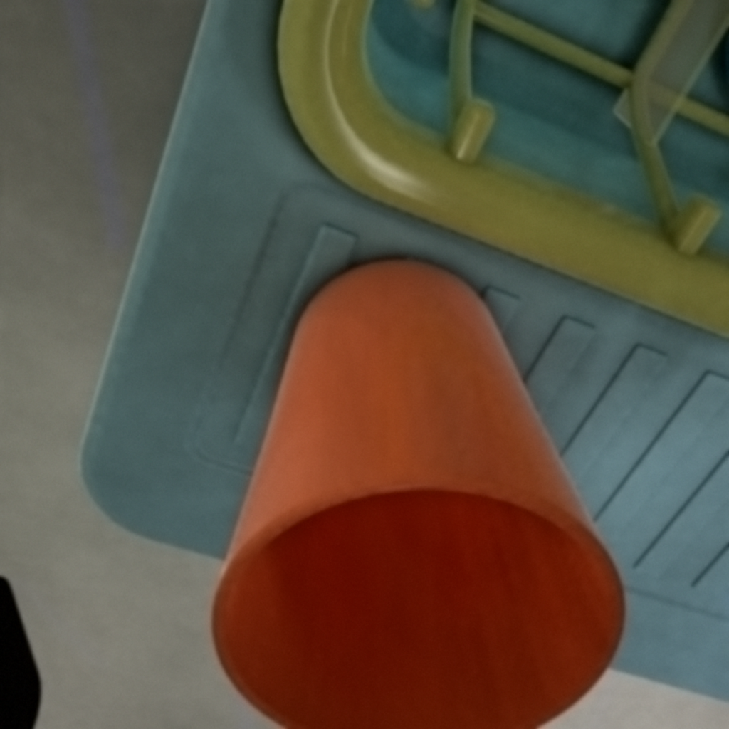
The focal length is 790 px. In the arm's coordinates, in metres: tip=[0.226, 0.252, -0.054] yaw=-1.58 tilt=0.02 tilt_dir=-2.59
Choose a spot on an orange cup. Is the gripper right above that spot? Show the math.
Orange cup: at (399, 502)
Where the gripper would land: (395, 391)
Gap right in the image ≈ 0.000 m
Gap up in the image ≈ -0.010 m
Image right, in the arm's axes = (cos(yaw), sin(yaw)) = (cos(-1.58), sin(-1.58)) = (-0.009, -1.000)
Image up, in the arm's axes = (-sin(yaw), cos(yaw)) = (1.000, -0.009)
Move = gap right · image right + gap up · image up = 0.000 · (-0.009, -1.000) + (-0.010) · (1.000, -0.009) = (-0.010, 0.000) m
Goal = tip + move = (0.226, 0.252) + (-0.010, 0.000) = (0.216, 0.252) m
Distance to move = √((-0.010)² + 0.000²) = 0.010 m
Lined up (within 0.02 m)? 0.010 < 0.02, so yes
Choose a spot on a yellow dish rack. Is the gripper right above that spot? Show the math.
Yellow dish rack: at (363, 119)
Where the gripper would land: (395, 391)
Gap right in the image ≈ -0.005 m
Gap up in the image ≈ 0.044 m
Image right, in the arm's axes = (cos(yaw), sin(yaw)) = (cos(-1.58), sin(-1.58)) = (-0.009, -1.000)
Image up, in the arm's axes = (-sin(yaw), cos(yaw)) = (1.000, -0.009)
Move = gap right · image right + gap up · image up = -0.005 · (-0.009, -1.000) + 0.044 · (1.000, -0.009) = (0.044, 0.005) m
Goal = tip + move = (0.226, 0.252) + (0.044, 0.005) = (0.270, 0.257) m
Distance to move = √(0.044² + 0.005²) = 0.044 m
Lined up (within 0.02 m)? 0.044 ≥ 0.02, so no
